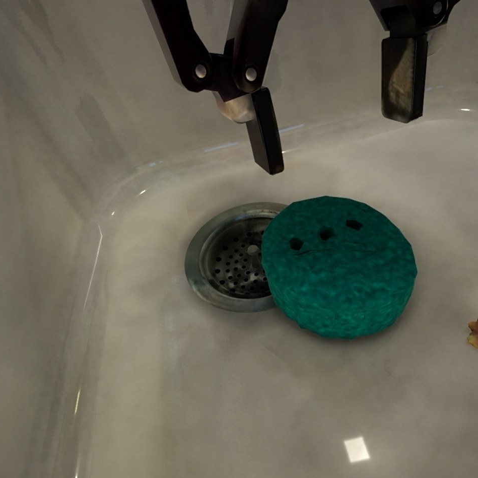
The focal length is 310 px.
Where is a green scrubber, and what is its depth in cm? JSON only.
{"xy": [343, 279], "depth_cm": 17.4}
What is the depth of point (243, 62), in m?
0.115
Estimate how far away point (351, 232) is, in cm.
19.9
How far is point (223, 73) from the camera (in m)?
0.120
